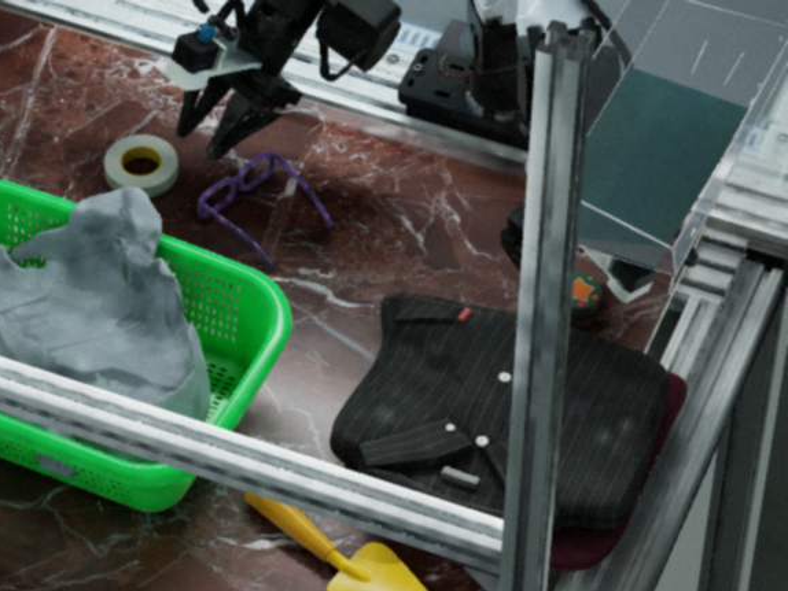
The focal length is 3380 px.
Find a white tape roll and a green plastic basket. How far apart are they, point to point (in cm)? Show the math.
White tape roll: pixel (126, 144), depth: about 331.8 cm
Green plastic basket: pixel (272, 321), depth: about 306.7 cm
Gap across the image: about 22.9 cm
Depth gap = 331.8 - 306.7 = 25.1 cm
Straight-line distance = sqrt(gap across the image^2 + depth gap^2) = sqrt(22.9^2 + 25.1^2) = 34.0 cm
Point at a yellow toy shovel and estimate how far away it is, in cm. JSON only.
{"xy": [371, 567], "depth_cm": 299.3}
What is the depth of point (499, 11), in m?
3.192
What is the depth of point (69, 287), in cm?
314.9
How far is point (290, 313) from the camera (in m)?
3.071
